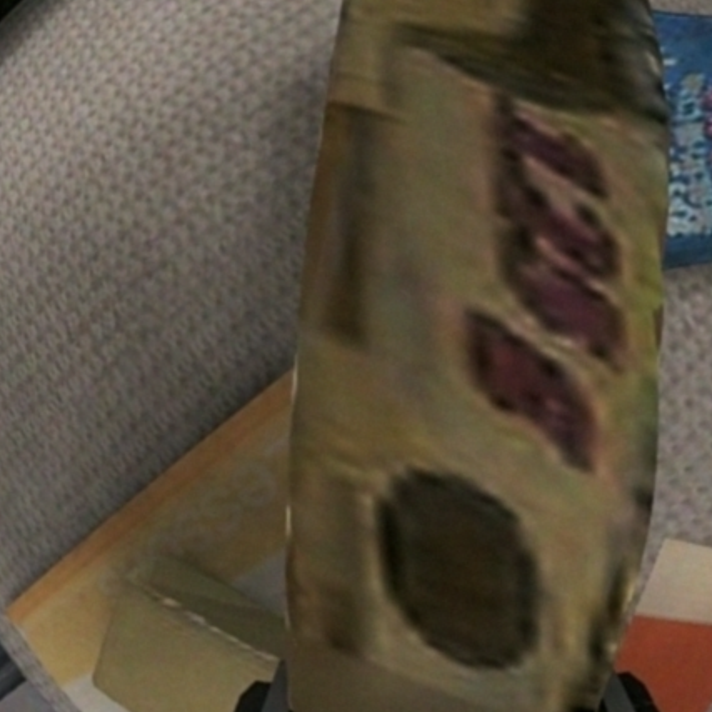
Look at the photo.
Input: Estimate depth: the gold snack package seen at column 536, row 95. Answer in centimetres.
Output: Approximately 7.3 cm
Input: Where along the depth axis is pixel column 571, row 122, counting from the camera? Answer in centimetres.
Output: Approximately 7.2 cm
Input: Figure out whether pixel column 706, row 254 or pixel column 591, row 230 is nearer the camera.
Output: Pixel column 591, row 230
